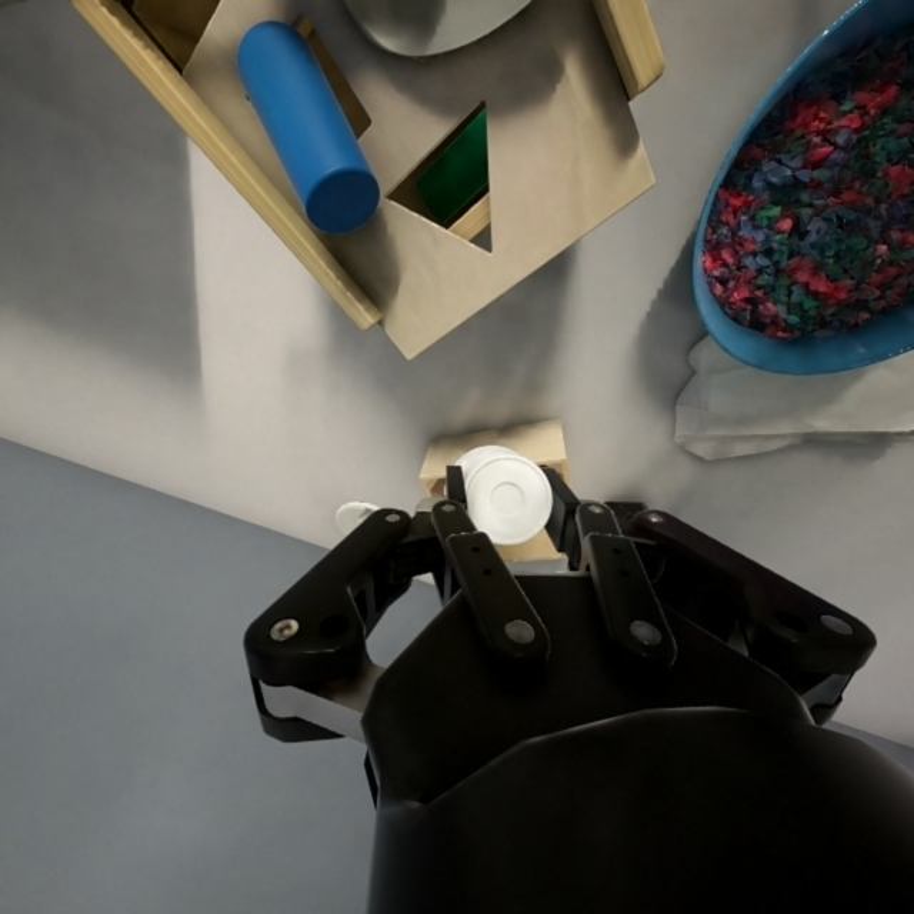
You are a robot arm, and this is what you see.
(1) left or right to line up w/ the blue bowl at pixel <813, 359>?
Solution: Right
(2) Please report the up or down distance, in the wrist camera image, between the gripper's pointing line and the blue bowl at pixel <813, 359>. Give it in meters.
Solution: Up: 0.049 meters
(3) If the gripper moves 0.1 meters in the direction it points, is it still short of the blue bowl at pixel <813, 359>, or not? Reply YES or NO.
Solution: NO
